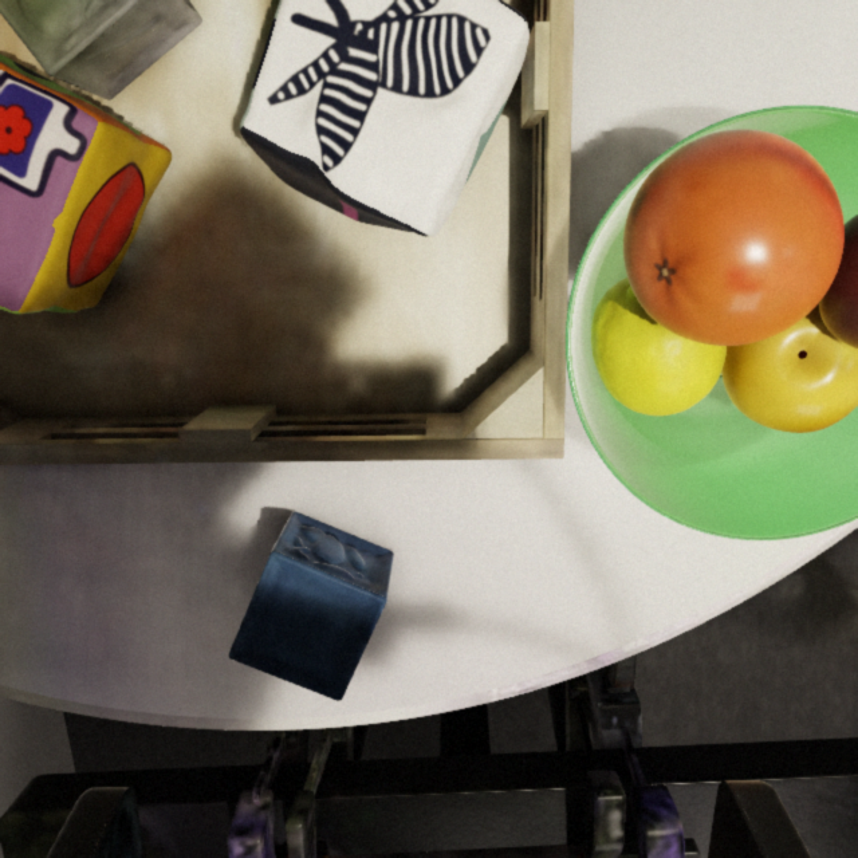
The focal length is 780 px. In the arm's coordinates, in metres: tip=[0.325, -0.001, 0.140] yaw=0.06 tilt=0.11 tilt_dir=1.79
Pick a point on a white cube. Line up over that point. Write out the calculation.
White cube: at (372, 99)
Going straight down, the gripper lands at: (437, 454)
Gap right in the image ≈ -0.022 m
Gap up in the image ≈ 0.131 m
Image right, in the arm's axes = (cos(yaw), sin(yaw)) = (cos(0.06), sin(0.06)) = (0.998, 0.060)
Image up, in the arm's axes = (-sin(yaw), cos(yaw)) = (-0.060, 0.998)
Move = gap right × image right + gap up × image up = -0.022 × (0.998, 0.060) + 0.131 × (-0.060, 0.998) = (-0.030, 0.129) m
Goal = tip + move = (0.325, -0.001) + (-0.030, 0.129) = (0.295, 0.128) m
Distance to move = √((-0.030)² + 0.129²) = 0.132 m
Lined up before moving (within 0.02 m)? 0.132 ≥ 0.02, so no
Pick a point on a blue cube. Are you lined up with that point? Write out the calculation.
Blue cube: at (318, 563)
Going straight down, the gripper lands at: (437, 454)
Gap right in the image ≈ -0.052 m
Gap up in the image ≈ -0.052 m
Image right, in the arm's axes = (cos(yaw), sin(yaw)) = (cos(0.06), sin(0.06)) = (0.998, 0.060)
Image up, in the arm's axes = (-sin(yaw), cos(yaw)) = (-0.060, 0.998)
Move = gap right × image right + gap up × image up = -0.052 × (0.998, 0.060) + (-0.052) × (-0.060, 0.998) = (-0.049, -0.055) m
Goal = tip + move = (0.325, -0.001) + (-0.049, -0.055) = (0.276, -0.056) m
Distance to move = √((-0.049)² + (-0.055)²) = 0.074 m
Lined up (within 0.02 m)? 0.074 ≥ 0.02, so no
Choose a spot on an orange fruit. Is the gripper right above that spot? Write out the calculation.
Orange fruit: at (767, 235)
Going straight down, the gripper lands at: (437, 454)
Gap right in the image ≈ 0.100 m
Gap up in the image ≈ 0.087 m
Image right, in the arm's axes = (cos(yaw), sin(yaw)) = (cos(0.06), sin(0.06)) = (0.998, 0.060)
Image up, in the arm's axes = (-sin(yaw), cos(yaw)) = (-0.060, 0.998)
Move = gap right × image right + gap up × image up = 0.100 × (0.998, 0.060) + 0.087 × (-0.060, 0.998) = (0.095, 0.093) m
Goal = tip + move = (0.325, -0.001) + (0.095, 0.093) = (0.420, 0.092) m
Distance to move = √(0.095² + 0.093²) = 0.133 m
Lined up (within 0.02 m)? 0.133 ≥ 0.02, so no
